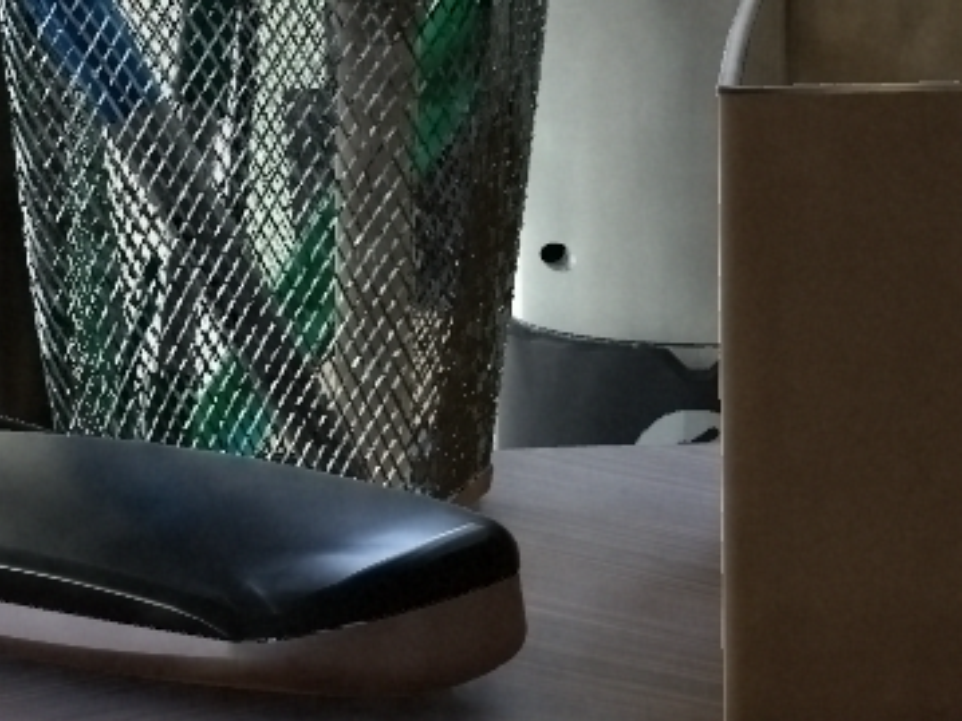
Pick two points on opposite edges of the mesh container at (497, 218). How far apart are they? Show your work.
Real size ≈ 9.5 cm
Opposite edges: (24, 254), (519, 254)
Size in pixels = 519 - 24 = 495 px
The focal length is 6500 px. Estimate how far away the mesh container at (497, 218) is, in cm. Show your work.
Depth = focal length · real size / size in pixels = 6500 · 9.5 / 495 = 124.7 cm
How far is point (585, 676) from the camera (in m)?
1.088
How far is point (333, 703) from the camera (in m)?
1.069
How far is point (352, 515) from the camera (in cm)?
106.0
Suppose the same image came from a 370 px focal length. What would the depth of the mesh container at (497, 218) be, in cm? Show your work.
Depth = focal length · real size / size in pixels = 370 · 9.5 / 495 = 7.1 cm
